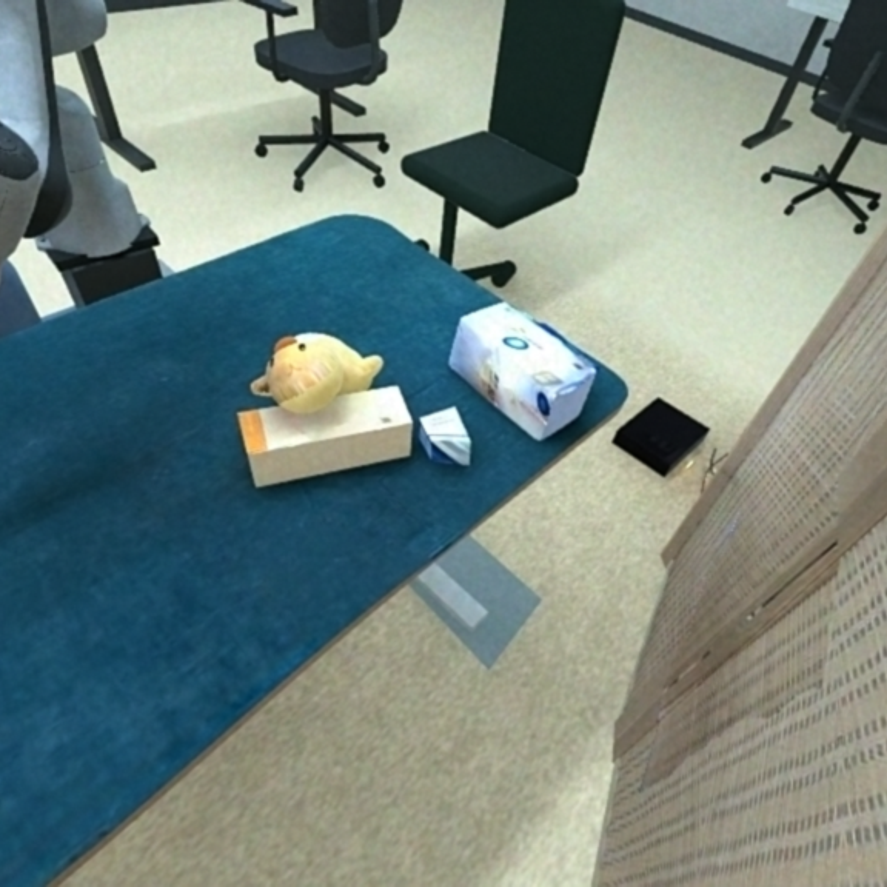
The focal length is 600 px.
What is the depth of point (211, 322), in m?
0.979
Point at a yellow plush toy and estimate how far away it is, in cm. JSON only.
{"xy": [302, 385], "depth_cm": 72.6}
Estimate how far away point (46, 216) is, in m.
0.605
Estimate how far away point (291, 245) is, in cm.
115.0
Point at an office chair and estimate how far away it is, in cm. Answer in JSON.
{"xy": [556, 134], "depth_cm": 200.3}
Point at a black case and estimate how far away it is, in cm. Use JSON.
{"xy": [653, 425], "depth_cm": 190.7}
